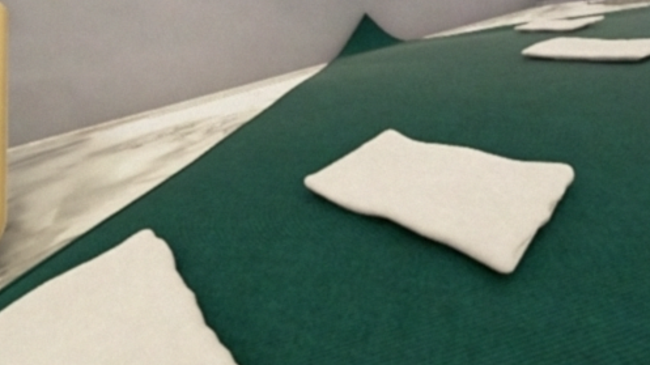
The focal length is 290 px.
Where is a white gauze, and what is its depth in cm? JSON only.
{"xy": [496, 233], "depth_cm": 6.8}
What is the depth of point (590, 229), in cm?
7.3
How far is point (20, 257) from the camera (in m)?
0.107
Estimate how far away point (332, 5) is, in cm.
38.2
